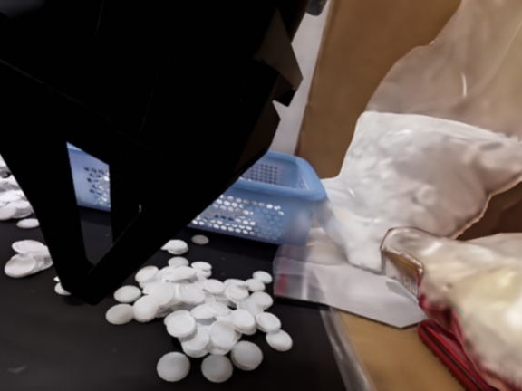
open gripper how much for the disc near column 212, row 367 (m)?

Approximately 0.015 meters.

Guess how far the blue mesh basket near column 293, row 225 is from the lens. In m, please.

Approximately 0.265 meters.

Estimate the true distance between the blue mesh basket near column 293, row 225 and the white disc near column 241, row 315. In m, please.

Approximately 0.115 meters.

